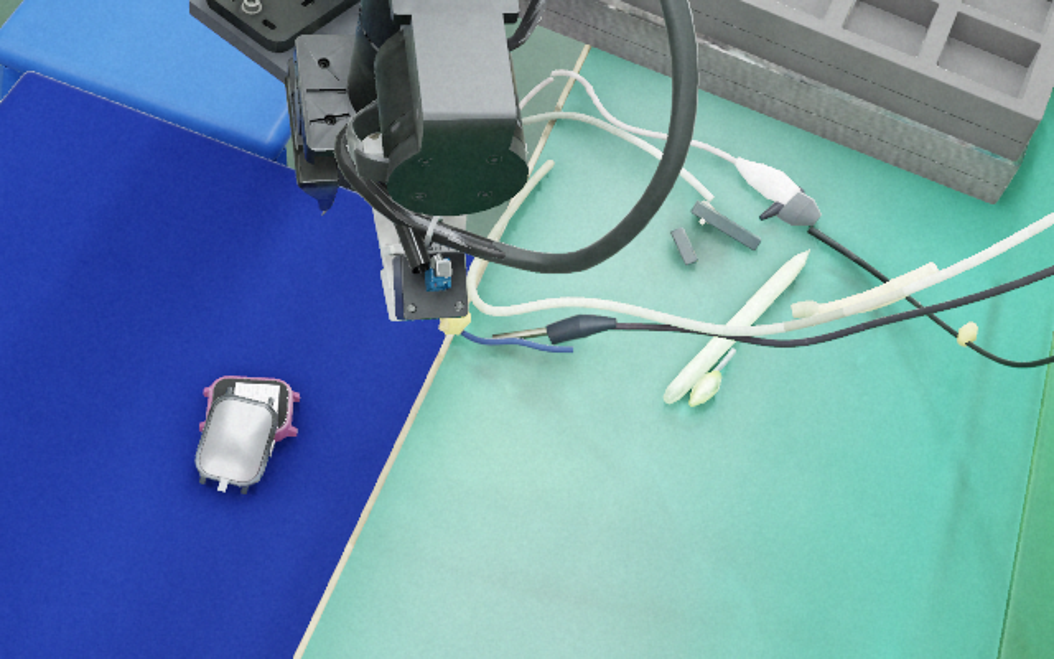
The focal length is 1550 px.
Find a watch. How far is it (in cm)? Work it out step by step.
Location: (242, 434)
Edges: (224, 490), (248, 397)
Span in the image = sqrt((248 - 224)^2 + (490 - 397)^2) = 96 px
Actual span ≈ 5.6 cm
Depth = focal length * actual span / span in the image = 1550 * 5.6 / 96 = 90.4 cm
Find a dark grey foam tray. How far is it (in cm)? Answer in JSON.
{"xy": [844, 116], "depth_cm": 99.0}
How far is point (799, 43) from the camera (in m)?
0.969
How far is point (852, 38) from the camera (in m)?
0.956
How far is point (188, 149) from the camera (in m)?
1.061
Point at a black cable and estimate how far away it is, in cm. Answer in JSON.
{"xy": [832, 243], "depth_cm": 94.9}
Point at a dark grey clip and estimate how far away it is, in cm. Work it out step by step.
Location: (751, 239)
Edges: (693, 205), (757, 248)
Span in the image = sqrt((757 - 693)^2 + (248 - 205)^2) = 77 px
Actual span ≈ 4.7 cm
Depth = focal length * actual span / span in the image = 1550 * 4.7 / 77 = 94.6 cm
